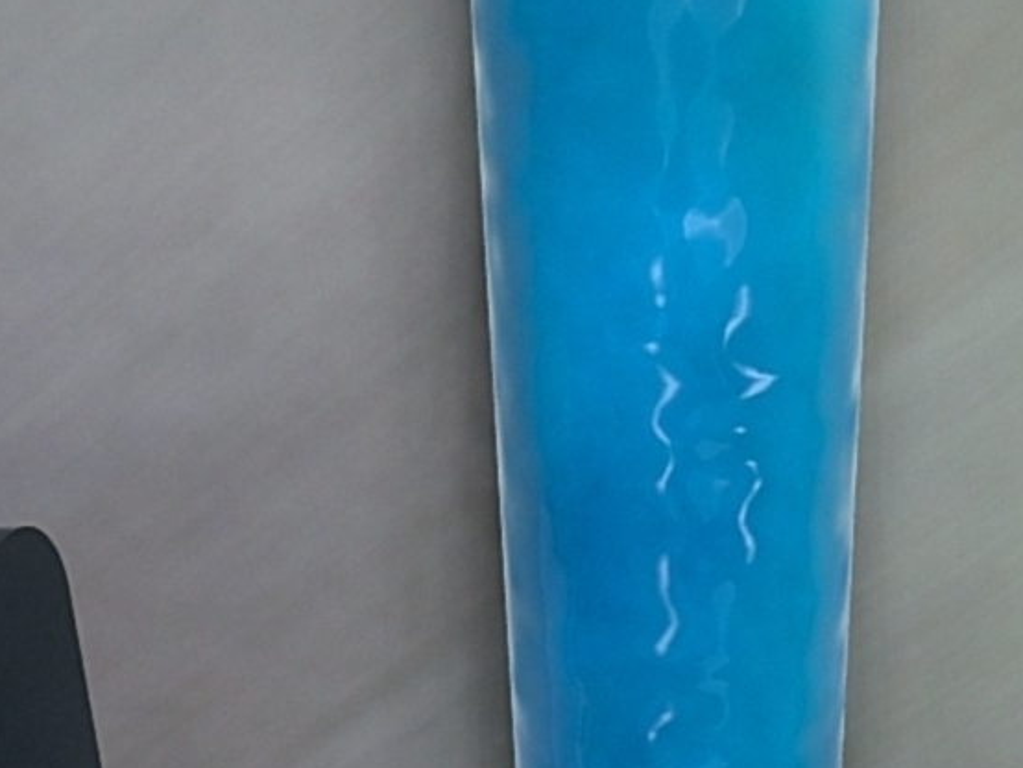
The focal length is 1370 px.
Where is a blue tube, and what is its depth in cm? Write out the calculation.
Location: (719, 726)
Edge pixels: (502, 540), (853, 540)
Size in the image = 853 - 502 = 351 px
Physical size ≈ 4.3 cm
Depth = focal length · physical size / size in the image = 1370 · 4.3 / 351 = 16.8 cm
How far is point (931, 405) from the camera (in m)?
0.196
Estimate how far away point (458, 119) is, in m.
0.180
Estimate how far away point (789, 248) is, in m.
0.145
